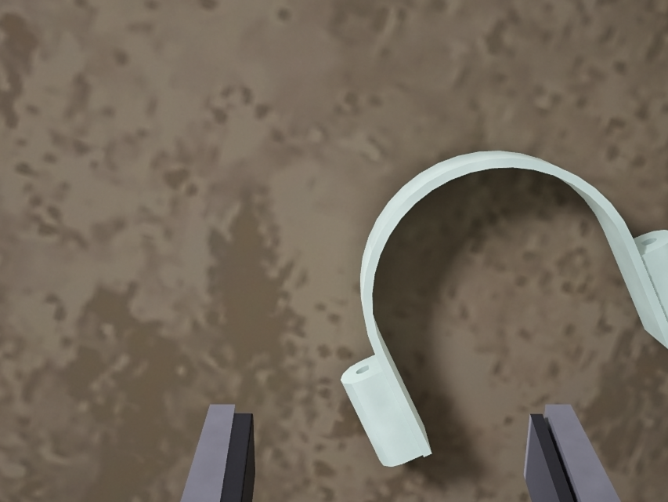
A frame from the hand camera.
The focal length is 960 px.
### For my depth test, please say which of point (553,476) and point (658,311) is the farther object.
point (658,311)

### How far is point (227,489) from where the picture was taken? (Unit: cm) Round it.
14

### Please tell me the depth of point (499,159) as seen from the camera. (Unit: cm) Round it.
31

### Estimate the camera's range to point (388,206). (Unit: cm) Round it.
33

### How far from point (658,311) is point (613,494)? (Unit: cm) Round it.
20

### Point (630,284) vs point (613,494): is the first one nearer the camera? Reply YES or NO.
NO

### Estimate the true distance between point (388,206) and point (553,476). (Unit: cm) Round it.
20

